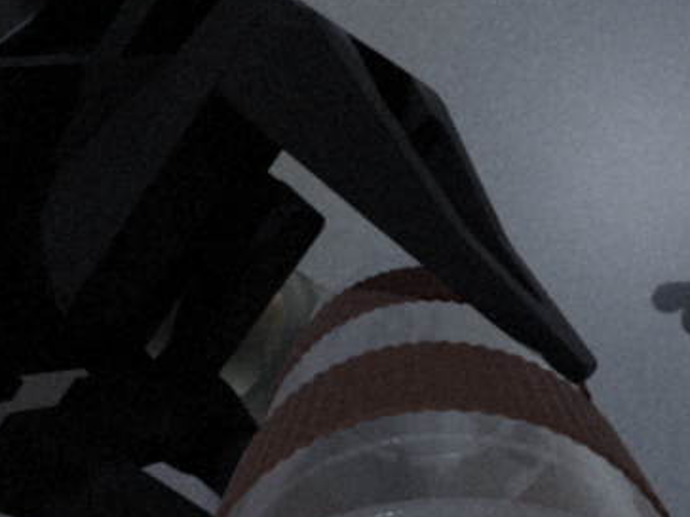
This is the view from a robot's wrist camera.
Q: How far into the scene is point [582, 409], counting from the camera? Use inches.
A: 4.5 in
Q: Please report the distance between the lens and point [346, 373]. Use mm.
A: 120 mm
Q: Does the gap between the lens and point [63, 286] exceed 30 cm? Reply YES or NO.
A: NO
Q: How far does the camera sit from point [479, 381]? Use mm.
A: 110 mm
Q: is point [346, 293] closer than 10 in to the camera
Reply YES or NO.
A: YES
